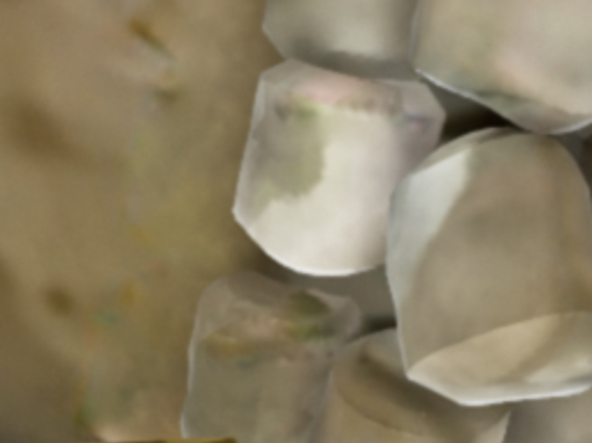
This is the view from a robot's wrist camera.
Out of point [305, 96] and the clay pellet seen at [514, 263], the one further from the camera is point [305, 96].
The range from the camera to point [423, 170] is 133 millimeters.
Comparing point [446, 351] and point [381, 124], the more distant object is point [381, 124].
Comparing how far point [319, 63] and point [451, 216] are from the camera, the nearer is point [451, 216].
